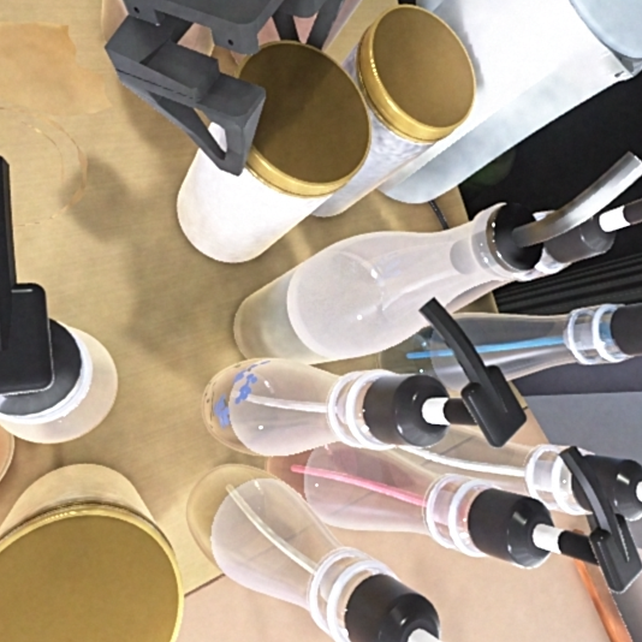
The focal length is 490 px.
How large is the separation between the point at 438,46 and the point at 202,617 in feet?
1.493

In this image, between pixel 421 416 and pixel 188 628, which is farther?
pixel 188 628

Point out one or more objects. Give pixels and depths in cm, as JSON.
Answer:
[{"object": "frosted pourer bottle", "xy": [375, 286], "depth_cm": 24.1}, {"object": "white jar", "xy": [232, 232], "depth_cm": 35.8}]

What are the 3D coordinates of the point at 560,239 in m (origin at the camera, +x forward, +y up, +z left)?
(0.258, 0.042, -0.125)

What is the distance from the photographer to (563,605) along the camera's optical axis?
21.39 inches

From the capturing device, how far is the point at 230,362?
41.7cm

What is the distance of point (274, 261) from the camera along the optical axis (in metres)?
0.450

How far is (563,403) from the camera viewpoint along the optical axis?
0.521 meters

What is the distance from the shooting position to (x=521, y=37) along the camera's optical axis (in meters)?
0.330

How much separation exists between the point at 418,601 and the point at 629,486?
0.126 metres

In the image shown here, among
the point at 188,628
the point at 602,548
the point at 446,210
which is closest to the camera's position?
the point at 602,548

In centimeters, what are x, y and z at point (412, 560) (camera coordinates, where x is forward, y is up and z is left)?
(46.7, -23.3, -8.8)

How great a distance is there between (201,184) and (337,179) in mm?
107

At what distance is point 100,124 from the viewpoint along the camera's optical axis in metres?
0.400

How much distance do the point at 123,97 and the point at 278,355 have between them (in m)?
0.255

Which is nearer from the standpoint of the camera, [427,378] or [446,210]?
[427,378]

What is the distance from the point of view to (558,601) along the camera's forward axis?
541 millimetres

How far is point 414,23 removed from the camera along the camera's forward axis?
1.086 ft
